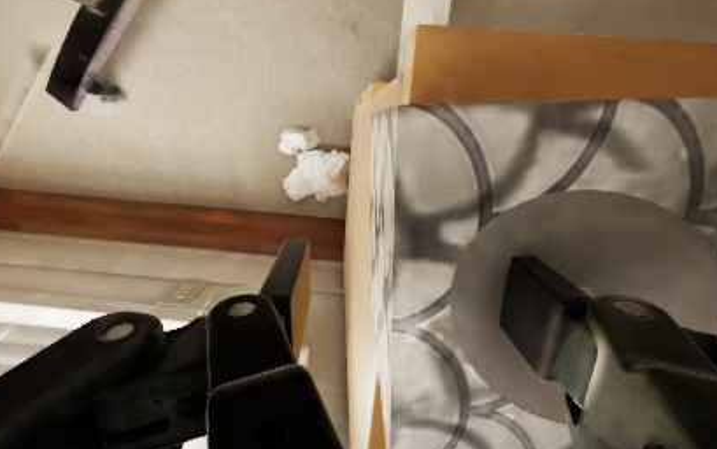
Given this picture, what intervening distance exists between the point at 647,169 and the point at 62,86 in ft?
3.583

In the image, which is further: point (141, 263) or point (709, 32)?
point (141, 263)

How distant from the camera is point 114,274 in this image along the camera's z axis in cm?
84.6

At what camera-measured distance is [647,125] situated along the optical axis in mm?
75

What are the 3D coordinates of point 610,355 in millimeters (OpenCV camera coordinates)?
(39, 20, 51)

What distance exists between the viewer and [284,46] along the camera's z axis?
86.3cm

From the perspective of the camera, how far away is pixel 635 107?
2.89 inches

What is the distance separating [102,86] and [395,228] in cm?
112.9

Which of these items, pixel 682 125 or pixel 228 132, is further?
pixel 228 132

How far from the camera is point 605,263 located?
91 millimetres

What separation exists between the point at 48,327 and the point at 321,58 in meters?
0.825

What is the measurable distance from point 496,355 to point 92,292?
3.171 feet

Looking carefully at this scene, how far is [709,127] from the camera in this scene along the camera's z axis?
0.075 meters

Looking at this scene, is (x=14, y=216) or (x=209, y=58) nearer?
(x=209, y=58)

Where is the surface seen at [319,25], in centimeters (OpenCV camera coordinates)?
(-10.6, -51.5, 84.9)

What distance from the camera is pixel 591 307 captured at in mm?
62

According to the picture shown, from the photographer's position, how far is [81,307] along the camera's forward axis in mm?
666
